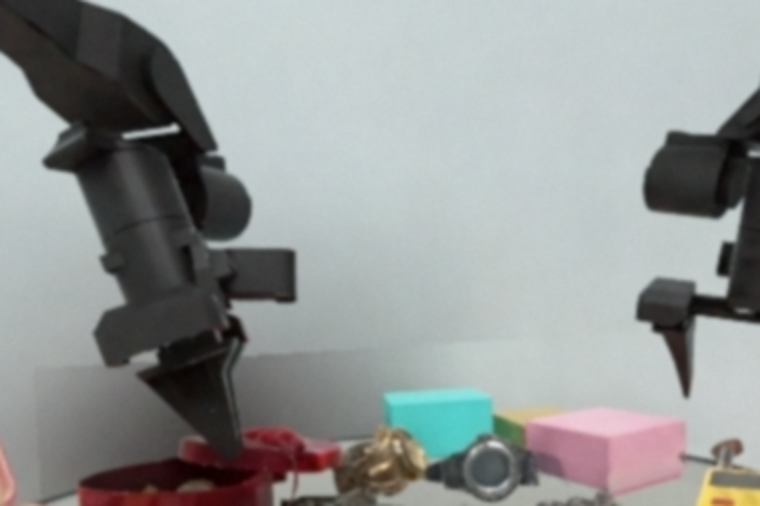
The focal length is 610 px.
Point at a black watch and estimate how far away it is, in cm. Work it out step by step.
Position in the image: (487, 479)
Edges: (470, 442), (494, 501)
Size in pixels = sqrt((494 - 470)^2 + (501 - 442)^2) = 64 px
Actual size ≈ 4.9 cm
Depth = focal length * actual size / size in pixels = 610 * 4.9 / 64 = 46.7 cm
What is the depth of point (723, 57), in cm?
95.8
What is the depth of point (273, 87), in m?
0.722
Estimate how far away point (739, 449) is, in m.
0.564
